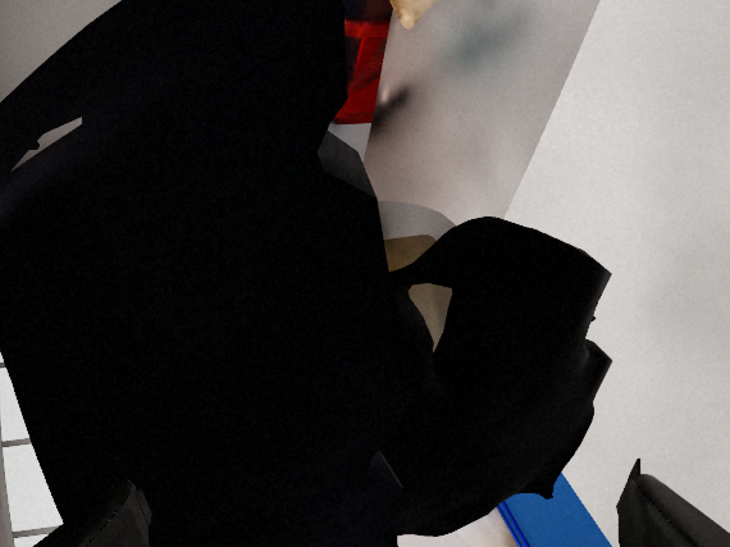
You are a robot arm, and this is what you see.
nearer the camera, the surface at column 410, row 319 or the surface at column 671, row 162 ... the surface at column 410, row 319
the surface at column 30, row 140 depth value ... 8.7 centimeters
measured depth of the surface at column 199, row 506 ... 17.6 centimeters
